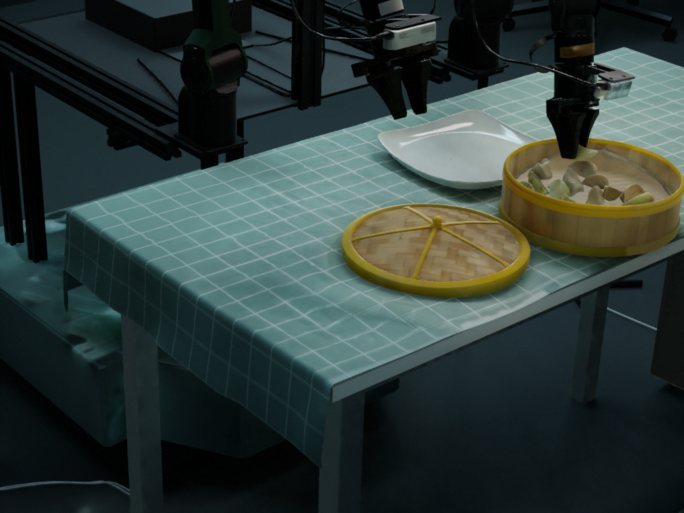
the bamboo steamer basket at (614,238) observed depth:
1.94 meters.
the round bamboo steamer lid at (384,254) z-depth:
1.89 meters.
farther object (the white square plate at (446,156) | point (635,57)):
Point (635,57).
